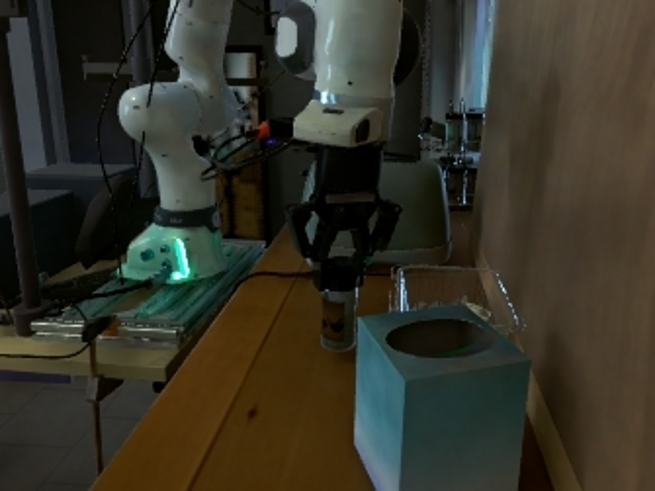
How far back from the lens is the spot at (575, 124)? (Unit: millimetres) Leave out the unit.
489
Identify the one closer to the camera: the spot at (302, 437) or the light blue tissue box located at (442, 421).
light blue tissue box located at (442, 421)
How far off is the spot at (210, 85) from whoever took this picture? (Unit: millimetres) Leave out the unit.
1100
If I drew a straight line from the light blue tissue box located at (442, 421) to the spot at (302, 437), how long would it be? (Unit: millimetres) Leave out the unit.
179
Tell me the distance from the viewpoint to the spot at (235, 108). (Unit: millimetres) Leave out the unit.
1192
